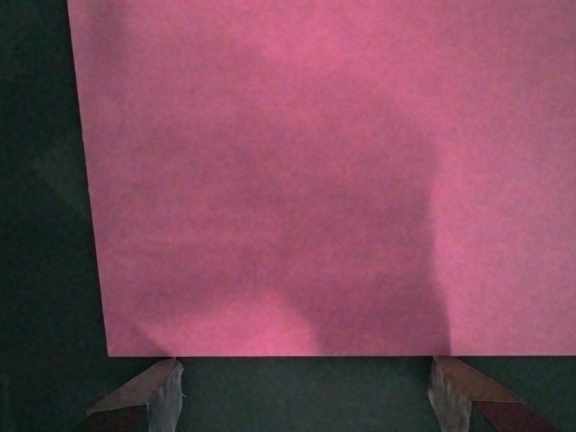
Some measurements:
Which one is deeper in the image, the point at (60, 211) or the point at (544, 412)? the point at (544, 412)
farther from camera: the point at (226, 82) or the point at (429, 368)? the point at (429, 368)
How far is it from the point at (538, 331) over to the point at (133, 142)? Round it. 11cm
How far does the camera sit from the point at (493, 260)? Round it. 16cm
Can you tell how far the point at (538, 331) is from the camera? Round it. 17cm
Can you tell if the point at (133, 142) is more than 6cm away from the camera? yes
